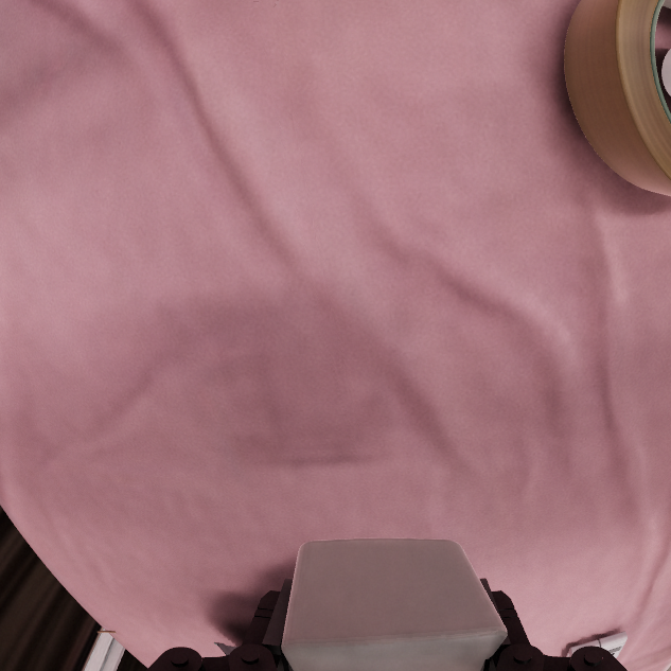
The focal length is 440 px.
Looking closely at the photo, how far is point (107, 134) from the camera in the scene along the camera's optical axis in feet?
0.565

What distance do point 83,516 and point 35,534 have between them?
10.2 cm

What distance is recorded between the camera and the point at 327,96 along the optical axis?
15.8 centimetres

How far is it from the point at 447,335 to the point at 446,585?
116 millimetres

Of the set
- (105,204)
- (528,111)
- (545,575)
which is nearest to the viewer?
(528,111)

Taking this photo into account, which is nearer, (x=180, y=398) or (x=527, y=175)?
(x=527, y=175)

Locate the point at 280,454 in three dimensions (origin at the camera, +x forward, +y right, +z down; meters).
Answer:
(0.235, -0.031, 0.065)

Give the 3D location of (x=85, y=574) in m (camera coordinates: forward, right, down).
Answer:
(0.336, -0.245, 0.231)

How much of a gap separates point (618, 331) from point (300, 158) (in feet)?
0.560

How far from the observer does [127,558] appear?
0.307 metres

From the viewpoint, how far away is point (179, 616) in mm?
341

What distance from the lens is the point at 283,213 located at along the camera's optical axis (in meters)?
0.181

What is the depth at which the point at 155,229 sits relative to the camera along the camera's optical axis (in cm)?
18.9

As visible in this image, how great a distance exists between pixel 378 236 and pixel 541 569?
266 mm

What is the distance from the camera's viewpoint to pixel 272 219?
0.598 feet

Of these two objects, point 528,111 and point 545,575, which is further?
point 545,575

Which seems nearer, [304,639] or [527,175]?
[304,639]

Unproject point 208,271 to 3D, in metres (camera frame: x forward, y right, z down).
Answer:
(0.195, -0.059, -0.028)

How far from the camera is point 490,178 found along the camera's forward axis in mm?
165

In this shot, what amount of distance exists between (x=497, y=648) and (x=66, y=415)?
0.267 m

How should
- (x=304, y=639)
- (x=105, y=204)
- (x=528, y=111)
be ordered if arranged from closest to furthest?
(x=304, y=639)
(x=528, y=111)
(x=105, y=204)

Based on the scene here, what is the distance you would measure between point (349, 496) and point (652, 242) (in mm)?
212

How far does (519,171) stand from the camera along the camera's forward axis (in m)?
0.162
